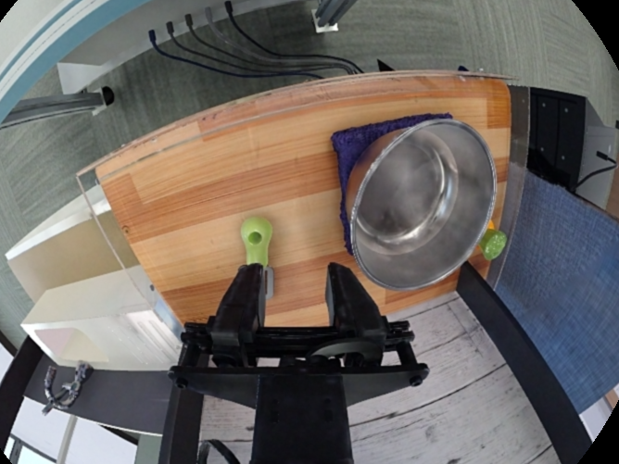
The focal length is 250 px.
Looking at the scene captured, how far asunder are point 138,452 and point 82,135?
1.109 metres

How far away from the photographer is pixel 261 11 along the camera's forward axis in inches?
18.58

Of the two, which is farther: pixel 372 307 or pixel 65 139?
pixel 65 139

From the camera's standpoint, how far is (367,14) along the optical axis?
50.5cm

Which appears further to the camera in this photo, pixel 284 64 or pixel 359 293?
pixel 284 64

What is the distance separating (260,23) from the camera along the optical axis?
0.490 m

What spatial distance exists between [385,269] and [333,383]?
0.118m

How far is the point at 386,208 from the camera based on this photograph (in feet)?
0.620

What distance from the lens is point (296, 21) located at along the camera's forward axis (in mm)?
501

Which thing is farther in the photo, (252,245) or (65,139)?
(65,139)

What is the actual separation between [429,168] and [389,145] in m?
0.085

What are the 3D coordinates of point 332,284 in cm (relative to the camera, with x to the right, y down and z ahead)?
(1.1, 2.4, 11.4)

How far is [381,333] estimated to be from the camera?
0.288 ft

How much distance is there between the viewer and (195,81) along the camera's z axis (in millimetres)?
538

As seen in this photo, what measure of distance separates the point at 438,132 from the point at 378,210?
7.5 cm

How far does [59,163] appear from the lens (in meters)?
0.534

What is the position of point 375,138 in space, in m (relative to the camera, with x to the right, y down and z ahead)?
(0.046, -0.065, 0.162)
